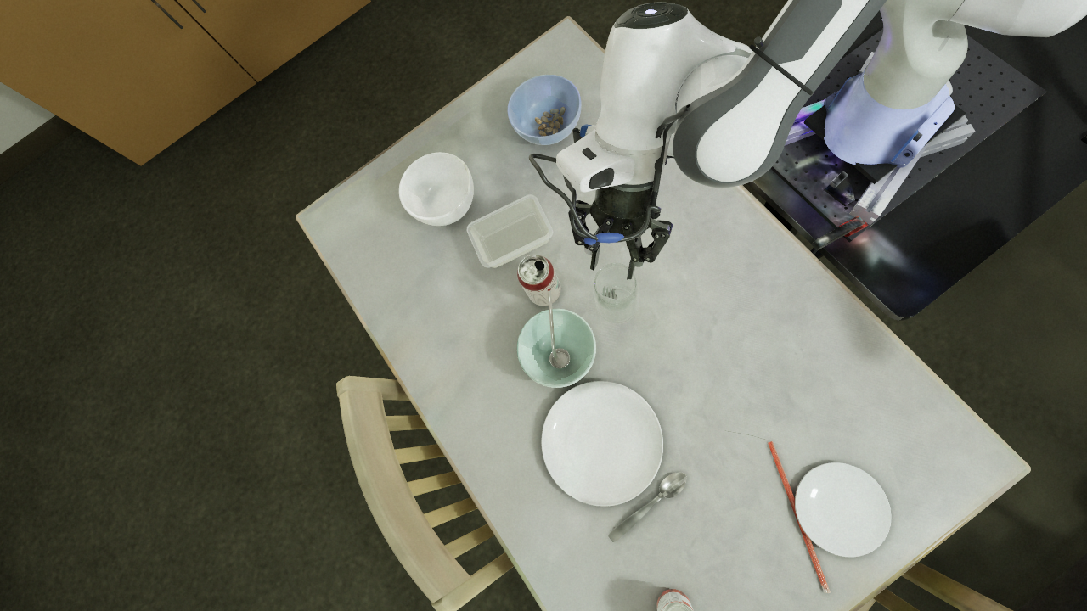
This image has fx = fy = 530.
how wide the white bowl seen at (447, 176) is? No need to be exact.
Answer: 15 cm.
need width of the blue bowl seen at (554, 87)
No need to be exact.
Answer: 15 cm.
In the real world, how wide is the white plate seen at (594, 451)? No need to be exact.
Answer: 21 cm.
